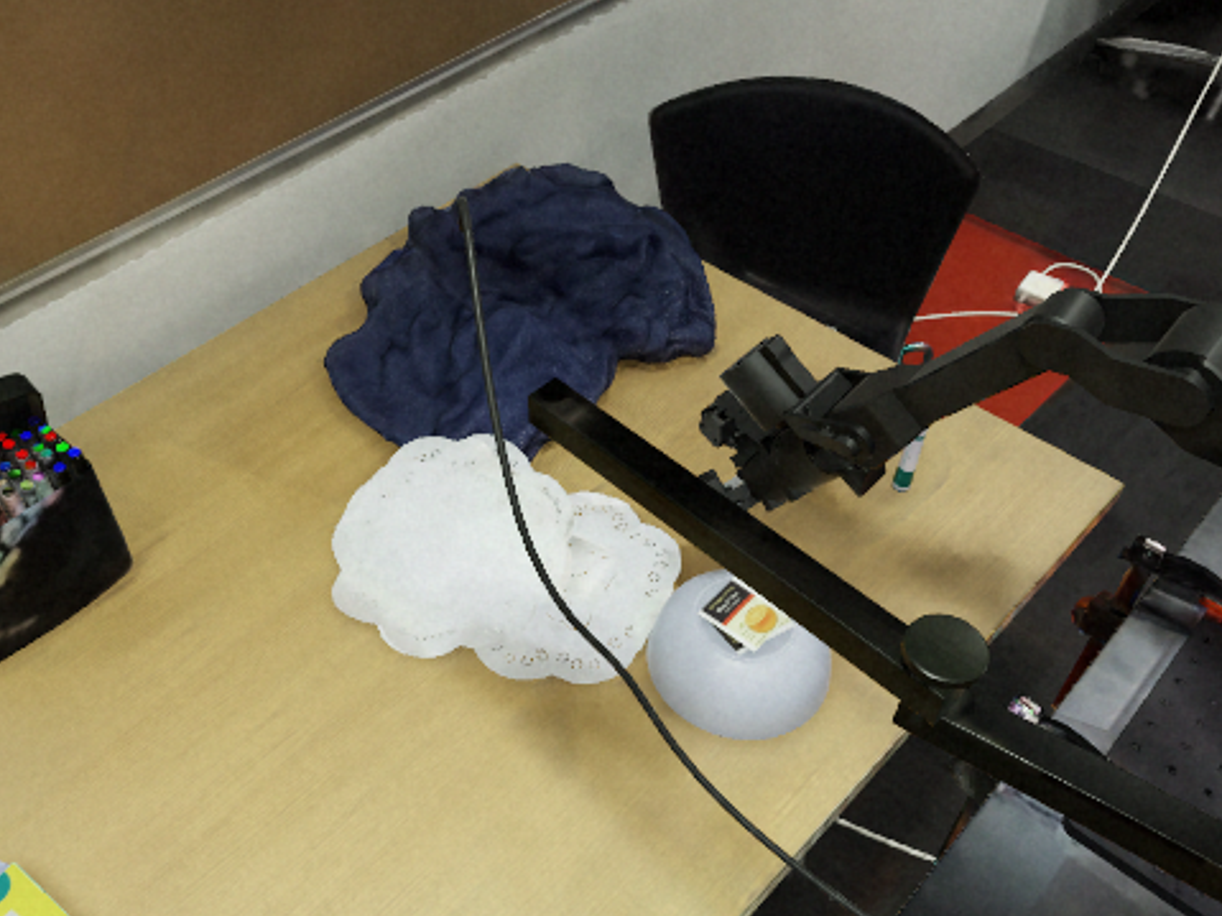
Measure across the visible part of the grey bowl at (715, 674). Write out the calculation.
True span ≈ 16.1 cm
Opposite edges: (660, 611), (807, 721)
Apparent span = √((807 − 660)² + (721 − 611)²) = 184 px
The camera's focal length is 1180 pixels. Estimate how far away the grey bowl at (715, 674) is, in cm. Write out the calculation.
Depth = focal length × true span ÷ apparent span = 1180 × 16.1 ÷ 184 = 103.2 cm
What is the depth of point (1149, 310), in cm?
75.7
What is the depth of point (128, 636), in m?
1.18
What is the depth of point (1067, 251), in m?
2.68
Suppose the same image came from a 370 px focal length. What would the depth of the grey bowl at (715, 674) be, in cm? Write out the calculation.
Depth = focal length × true span ÷ apparent span = 370 × 16.1 ÷ 184 = 32.4 cm
